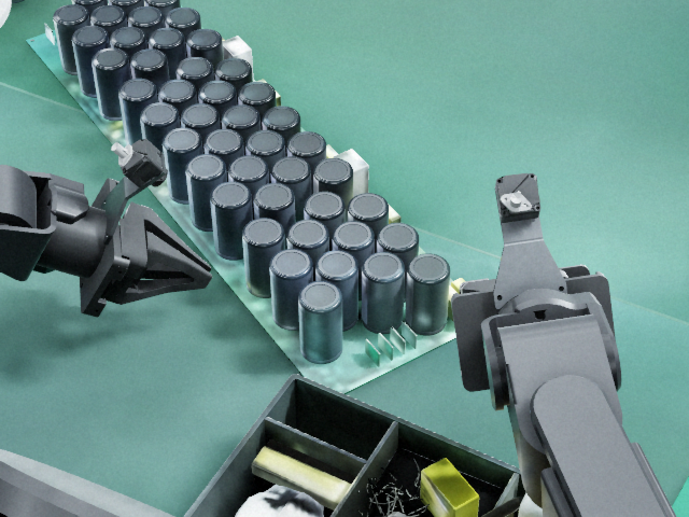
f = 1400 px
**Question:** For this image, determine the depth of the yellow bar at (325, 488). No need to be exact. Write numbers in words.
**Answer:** One hundred one centimetres

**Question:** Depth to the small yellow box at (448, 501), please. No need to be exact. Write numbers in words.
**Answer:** Ninety-six centimetres

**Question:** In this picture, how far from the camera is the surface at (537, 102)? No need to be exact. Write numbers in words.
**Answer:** One hundred forty centimetres

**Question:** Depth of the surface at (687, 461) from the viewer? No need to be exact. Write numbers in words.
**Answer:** One hundred eight centimetres

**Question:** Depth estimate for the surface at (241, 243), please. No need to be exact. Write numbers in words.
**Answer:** One hundred twenty-three centimetres

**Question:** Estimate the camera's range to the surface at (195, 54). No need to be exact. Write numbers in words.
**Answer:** One hundred thirty-six centimetres

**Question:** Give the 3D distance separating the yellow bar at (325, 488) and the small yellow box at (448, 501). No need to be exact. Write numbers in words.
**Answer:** Ten centimetres

